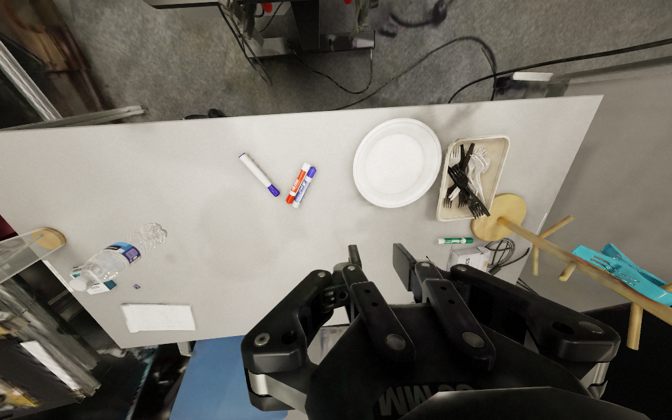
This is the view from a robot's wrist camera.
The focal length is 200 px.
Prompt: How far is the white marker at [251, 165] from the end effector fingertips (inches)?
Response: 16.3 inches

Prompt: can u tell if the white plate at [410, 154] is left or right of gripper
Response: right

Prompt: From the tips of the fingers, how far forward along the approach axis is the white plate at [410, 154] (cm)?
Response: 37.1 centimetres

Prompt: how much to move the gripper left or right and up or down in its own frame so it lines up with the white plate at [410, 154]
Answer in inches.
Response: right 6.3 inches / up 4.1 inches

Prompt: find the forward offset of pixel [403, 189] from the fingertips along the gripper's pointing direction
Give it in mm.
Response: 392 millimetres

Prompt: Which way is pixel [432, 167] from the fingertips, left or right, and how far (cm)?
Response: right 21.6 centimetres

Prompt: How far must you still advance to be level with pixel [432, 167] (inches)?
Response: 14.3 inches

